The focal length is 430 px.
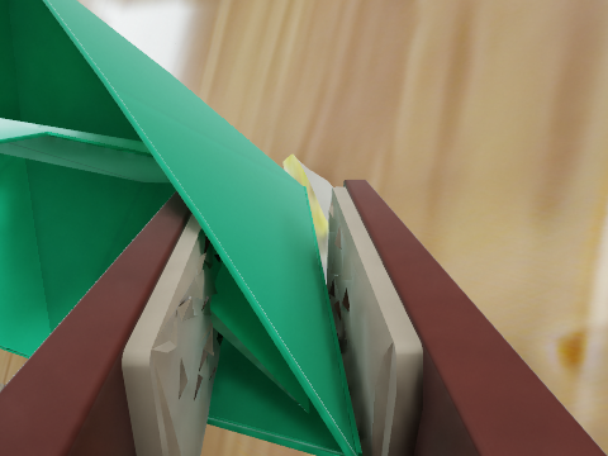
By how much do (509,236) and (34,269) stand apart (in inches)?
10.12

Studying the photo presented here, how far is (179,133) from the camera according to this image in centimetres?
6.6

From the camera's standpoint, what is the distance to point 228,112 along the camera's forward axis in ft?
1.257

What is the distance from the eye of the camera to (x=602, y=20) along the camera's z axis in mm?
274

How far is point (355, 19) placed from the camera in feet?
1.135

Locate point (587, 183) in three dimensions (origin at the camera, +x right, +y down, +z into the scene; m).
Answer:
(0.168, -0.027, 0.263)

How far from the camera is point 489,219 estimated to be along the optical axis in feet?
0.921

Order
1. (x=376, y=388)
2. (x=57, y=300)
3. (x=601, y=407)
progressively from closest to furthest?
(x=376, y=388) → (x=57, y=300) → (x=601, y=407)

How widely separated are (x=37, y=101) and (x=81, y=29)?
6.4 cm

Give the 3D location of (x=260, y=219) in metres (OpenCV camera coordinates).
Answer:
(-0.007, -0.001, 0.064)

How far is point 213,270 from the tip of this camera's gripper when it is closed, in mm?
16

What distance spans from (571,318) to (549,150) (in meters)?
0.102

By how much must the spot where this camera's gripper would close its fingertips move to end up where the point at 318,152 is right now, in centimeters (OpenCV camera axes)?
(1.6, -6.3, 26.9)

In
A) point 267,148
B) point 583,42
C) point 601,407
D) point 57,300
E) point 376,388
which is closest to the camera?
point 376,388

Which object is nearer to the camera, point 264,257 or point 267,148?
point 264,257

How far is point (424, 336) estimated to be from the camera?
3.1cm

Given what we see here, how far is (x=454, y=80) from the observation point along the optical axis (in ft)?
1.001

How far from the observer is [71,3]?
8.2 cm

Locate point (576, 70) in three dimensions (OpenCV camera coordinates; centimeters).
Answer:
(16.9, -9.8, 27.5)

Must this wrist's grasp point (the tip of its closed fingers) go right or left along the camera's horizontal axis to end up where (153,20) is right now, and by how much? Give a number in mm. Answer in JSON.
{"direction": "left", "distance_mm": 154}

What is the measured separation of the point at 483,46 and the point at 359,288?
313 millimetres

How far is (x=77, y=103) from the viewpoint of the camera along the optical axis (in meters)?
0.119

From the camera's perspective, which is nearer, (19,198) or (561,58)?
(19,198)

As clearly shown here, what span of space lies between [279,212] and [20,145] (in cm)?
5.9

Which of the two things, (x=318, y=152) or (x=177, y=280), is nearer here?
(x=177, y=280)

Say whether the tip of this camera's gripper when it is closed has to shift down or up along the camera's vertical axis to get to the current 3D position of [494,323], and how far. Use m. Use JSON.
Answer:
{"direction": "down", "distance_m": 0.055}

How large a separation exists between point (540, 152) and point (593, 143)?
28mm
